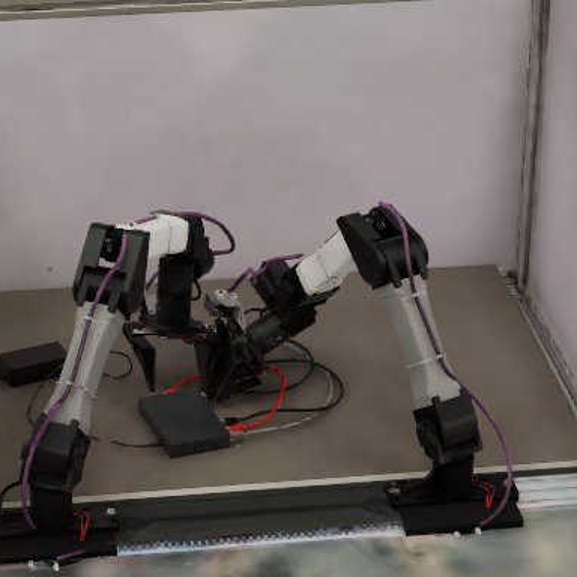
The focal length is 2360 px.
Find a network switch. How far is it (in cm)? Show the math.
Location: (184, 431)
Edges: (150, 429), (217, 416)
Apparent size = √((217 − 150)² + (429 − 416)²) = 68 px
True size ≈ 10.9 cm
Distance from the camera = focal length × true size / apparent size = 2360 × 10.9 / 68 = 378.3 cm
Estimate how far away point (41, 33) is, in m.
3.991
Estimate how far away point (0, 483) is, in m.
3.617
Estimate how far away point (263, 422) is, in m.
3.800
